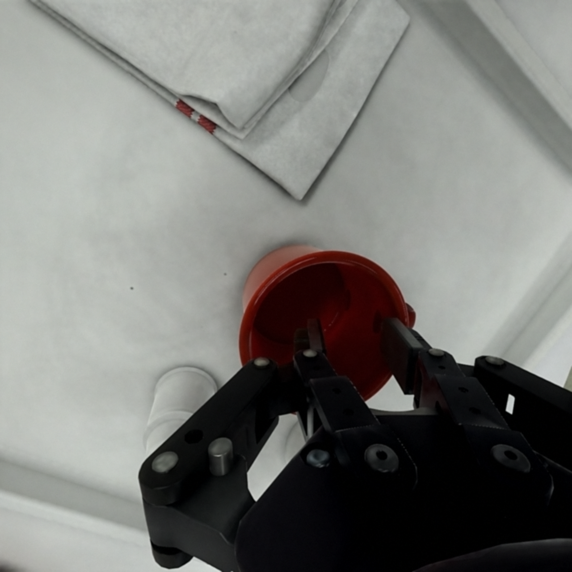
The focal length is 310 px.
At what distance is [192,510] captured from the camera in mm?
68

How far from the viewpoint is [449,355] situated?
4.68 inches

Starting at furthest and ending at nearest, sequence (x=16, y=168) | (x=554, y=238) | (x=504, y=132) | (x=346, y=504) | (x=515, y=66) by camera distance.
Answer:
1. (x=554, y=238)
2. (x=504, y=132)
3. (x=515, y=66)
4. (x=16, y=168)
5. (x=346, y=504)

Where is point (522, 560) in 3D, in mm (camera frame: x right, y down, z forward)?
(24, 28, 32)

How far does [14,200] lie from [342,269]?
210 millimetres

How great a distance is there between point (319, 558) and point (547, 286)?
1.073ft

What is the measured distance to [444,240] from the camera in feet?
0.823

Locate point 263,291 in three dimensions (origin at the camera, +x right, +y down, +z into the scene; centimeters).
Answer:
(-1.0, 0.2, 14.8)

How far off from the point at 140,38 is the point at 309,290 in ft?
0.586

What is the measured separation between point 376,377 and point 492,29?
0.736 ft

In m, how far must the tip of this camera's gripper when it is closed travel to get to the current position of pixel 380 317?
0.031

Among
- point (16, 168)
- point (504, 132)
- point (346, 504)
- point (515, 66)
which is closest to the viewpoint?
point (346, 504)

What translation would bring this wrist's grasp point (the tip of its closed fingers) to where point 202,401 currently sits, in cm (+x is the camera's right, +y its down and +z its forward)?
(-8.9, 5.1, 4.3)

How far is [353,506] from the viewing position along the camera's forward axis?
0.063m

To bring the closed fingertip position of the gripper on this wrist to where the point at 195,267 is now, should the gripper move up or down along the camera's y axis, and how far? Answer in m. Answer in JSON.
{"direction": "up", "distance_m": 0.039}

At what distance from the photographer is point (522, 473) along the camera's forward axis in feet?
0.198

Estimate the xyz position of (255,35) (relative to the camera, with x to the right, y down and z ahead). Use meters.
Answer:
(-0.016, -0.134, 0.167)

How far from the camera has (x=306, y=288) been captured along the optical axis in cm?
23.6

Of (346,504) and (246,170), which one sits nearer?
(346,504)

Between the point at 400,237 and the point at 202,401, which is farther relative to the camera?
the point at 400,237

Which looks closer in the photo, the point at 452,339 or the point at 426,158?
the point at 426,158

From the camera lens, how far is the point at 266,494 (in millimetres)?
67

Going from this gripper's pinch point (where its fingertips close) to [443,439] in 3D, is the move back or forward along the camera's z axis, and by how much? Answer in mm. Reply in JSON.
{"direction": "back", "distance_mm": 86}

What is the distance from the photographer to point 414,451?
0.252ft

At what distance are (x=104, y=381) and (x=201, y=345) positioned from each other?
7.3 centimetres

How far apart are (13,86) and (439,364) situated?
0.257m

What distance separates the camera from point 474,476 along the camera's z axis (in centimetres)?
6.5
